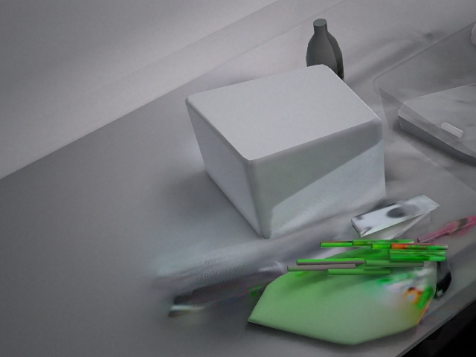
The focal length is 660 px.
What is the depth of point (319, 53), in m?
1.37
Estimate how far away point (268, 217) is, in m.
1.22
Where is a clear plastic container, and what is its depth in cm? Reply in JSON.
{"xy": [449, 68], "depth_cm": 143.8}
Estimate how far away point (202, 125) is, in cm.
124.4
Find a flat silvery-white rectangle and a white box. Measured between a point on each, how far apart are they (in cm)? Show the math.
Flat silvery-white rectangle: pixel (381, 223), depth ≈ 116.1 cm
White box: pixel (282, 142), depth ≈ 113.9 cm
Difference in the image plane ≈ 22.4 cm
Depth difference = 116.1 − 113.9 = 2.2 cm
Straight-line distance = √(difference in the image plane² + depth difference²) = √(22.4² + 2.2²) = 22.5 cm
